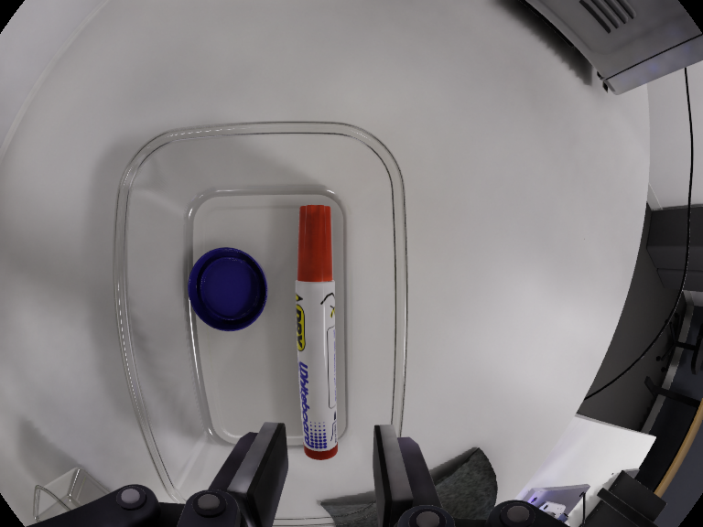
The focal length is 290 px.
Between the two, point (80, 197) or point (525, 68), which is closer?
point (80, 197)

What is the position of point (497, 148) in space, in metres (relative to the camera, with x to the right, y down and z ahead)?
(0.098, -0.077, 0.167)

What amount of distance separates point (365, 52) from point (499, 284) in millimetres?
172

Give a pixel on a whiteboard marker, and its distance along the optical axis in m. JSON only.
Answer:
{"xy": [317, 331], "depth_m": 0.130}

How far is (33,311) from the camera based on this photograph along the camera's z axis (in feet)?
0.382

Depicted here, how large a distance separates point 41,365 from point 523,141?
1.307 feet

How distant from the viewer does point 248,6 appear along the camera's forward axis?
136 millimetres

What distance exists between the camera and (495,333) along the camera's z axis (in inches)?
6.69

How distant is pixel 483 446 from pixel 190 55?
13.57 inches

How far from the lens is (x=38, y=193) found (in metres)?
0.115

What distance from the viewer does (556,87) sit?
0.178m

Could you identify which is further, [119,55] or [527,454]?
[527,454]

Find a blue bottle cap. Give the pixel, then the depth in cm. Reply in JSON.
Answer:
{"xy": [215, 288], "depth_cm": 13.8}

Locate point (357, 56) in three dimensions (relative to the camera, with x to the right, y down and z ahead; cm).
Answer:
(0.4, -13.1, 15.0)

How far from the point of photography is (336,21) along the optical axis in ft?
0.481

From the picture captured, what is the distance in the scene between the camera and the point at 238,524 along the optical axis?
3.9 cm

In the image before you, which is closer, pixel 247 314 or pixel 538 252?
pixel 247 314

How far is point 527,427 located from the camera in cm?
18.1

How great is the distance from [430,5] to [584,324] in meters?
0.291
